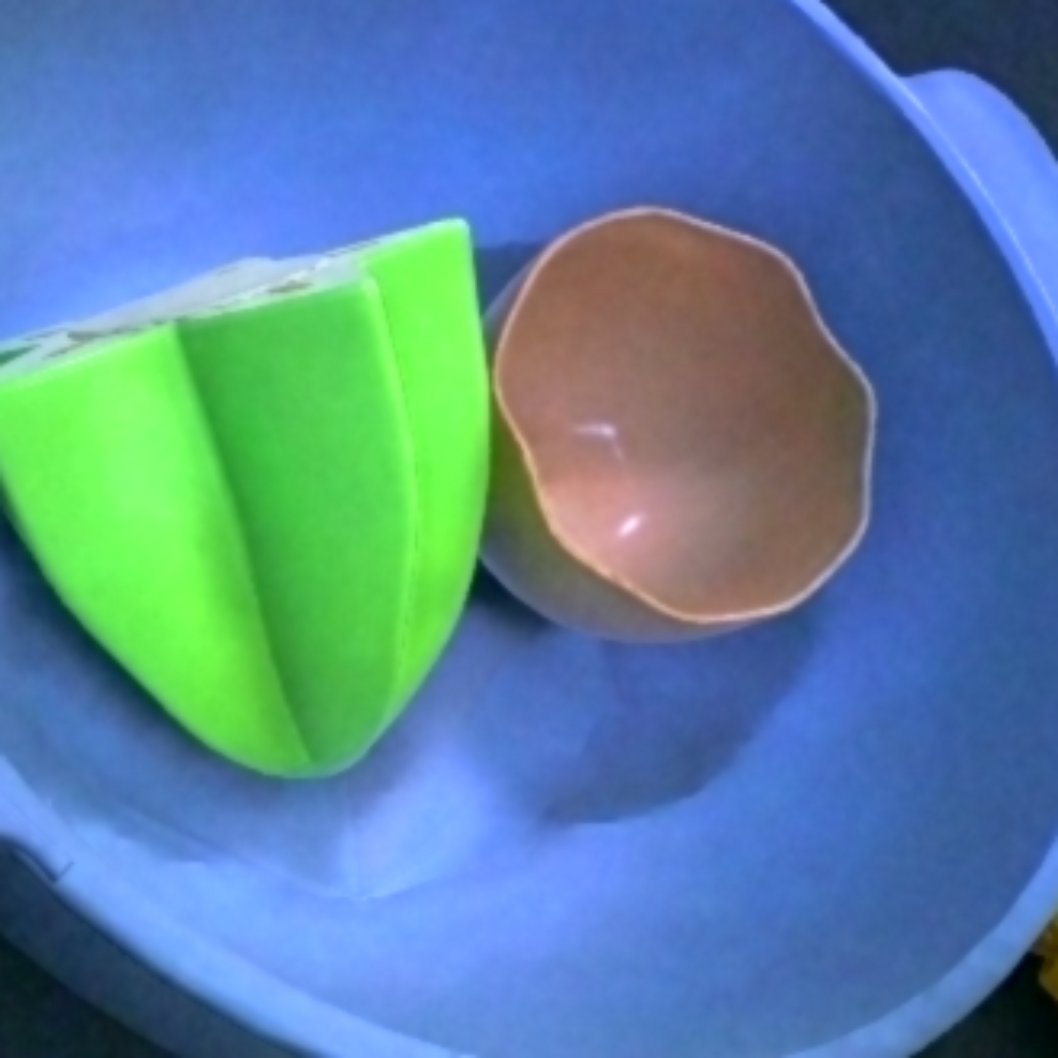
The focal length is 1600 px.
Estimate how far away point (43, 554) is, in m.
0.125
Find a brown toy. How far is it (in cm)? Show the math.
Location: (619, 438)
Endpoints: (678, 213), (678, 643)
Apparent size = 643 - 213 = 430 px
Actual size ≈ 4.5 cm
Depth = focal length · actual size / apparent size = 1600 · 4.5 / 430 = 16.7 cm
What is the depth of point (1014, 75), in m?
0.278
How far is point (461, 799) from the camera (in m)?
0.164
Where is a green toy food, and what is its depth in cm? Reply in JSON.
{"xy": [258, 413], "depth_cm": 12.6}
